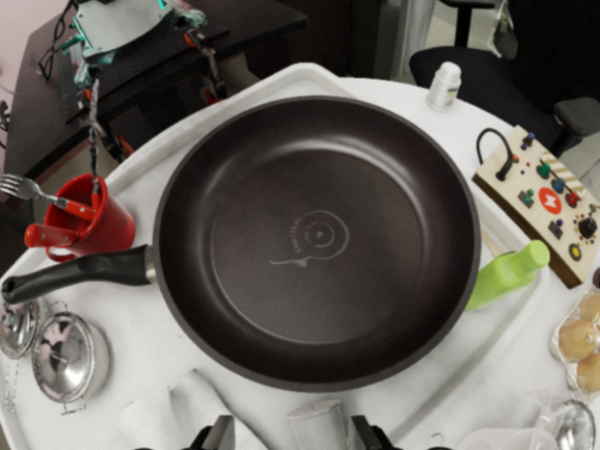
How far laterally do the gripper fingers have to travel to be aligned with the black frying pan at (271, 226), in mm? Left 21 millimeters
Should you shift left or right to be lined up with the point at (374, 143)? Right
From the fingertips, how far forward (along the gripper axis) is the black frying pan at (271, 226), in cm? 17.9 centimeters
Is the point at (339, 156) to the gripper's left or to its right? Right
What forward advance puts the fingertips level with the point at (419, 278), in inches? 5.9 inches
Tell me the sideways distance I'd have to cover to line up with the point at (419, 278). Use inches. Right 5.0 inches
